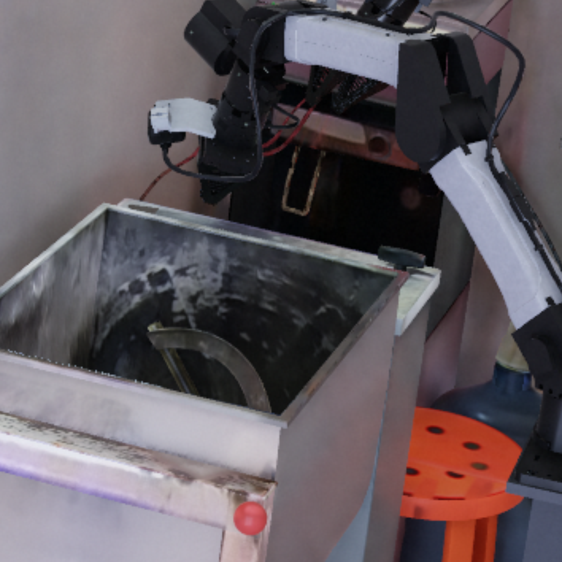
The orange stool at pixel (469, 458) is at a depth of 12.5 feet.
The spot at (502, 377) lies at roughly 13.3 feet from the camera.
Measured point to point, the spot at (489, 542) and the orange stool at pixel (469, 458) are 0.5 feet apart.
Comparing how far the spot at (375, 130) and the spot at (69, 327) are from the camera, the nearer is the spot at (69, 327).
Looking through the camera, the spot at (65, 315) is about 10.8 feet away.
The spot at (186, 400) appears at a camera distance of 9.4 feet.
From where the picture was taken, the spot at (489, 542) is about 12.8 feet away.
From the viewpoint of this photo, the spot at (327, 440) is 10.1 feet away.
